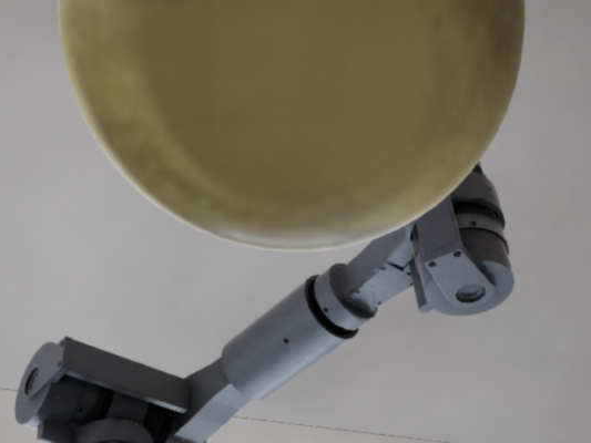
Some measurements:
(1) Is the gap between the camera and pixel column 100, row 16 smaller than 2 inches?
Solution: No.
(2) Say which is more distant from the camera: pixel column 68, row 402 or pixel column 169, row 132.
Solution: Pixel column 68, row 402.
(3) Camera distance of pixel column 507, row 58?
Solution: 4.1 inches.
(4) Estimate, in the real 3D scene, the distance from pixel column 68, row 402 to pixel column 100, row 16.
Solution: About 26.3 inches apart.
(5) Say whether pixel column 442, row 131 is located less than 6.6 inches from the camera that shot this.
Solution: Yes.
(6) How far does the camera sit from pixel column 490, row 55?
Solution: Depth: 4.0 inches.
(7) What's the z-distance of pixel column 409, row 157 from the camera?
Solution: That's 4.2 inches.
